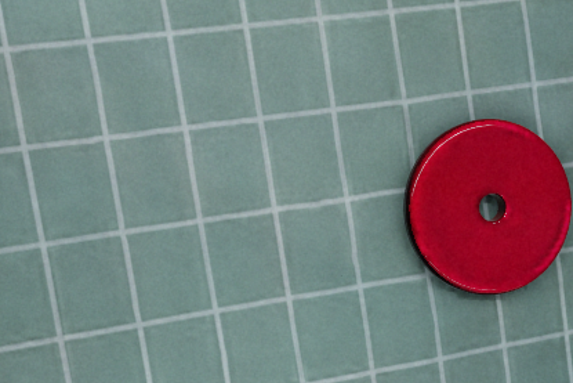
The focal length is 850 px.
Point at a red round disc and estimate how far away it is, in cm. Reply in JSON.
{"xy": [533, 176], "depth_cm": 46.6}
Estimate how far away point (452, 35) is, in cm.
46.4
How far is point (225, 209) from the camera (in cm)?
44.1
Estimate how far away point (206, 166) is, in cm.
43.7
